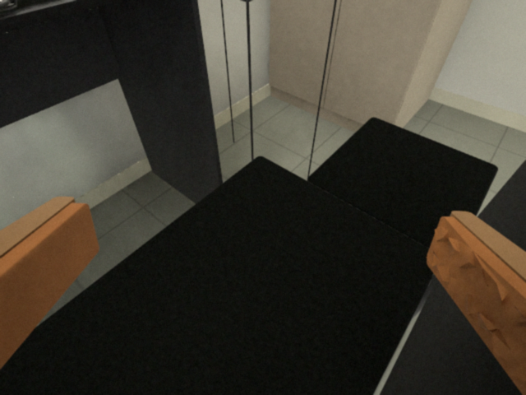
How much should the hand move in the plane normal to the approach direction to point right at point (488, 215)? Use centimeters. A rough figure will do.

27 centimeters right and 15 centimeters down.

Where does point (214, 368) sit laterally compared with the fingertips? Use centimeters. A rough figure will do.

7 centimeters left.

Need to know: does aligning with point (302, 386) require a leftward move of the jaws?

No.

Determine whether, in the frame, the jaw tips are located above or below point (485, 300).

Above.

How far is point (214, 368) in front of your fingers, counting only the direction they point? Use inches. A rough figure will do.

9 inches.

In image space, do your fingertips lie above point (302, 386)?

Yes.

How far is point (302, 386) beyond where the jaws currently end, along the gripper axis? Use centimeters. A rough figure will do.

21 centimeters.

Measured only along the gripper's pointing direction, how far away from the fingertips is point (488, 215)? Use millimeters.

272 millimeters.

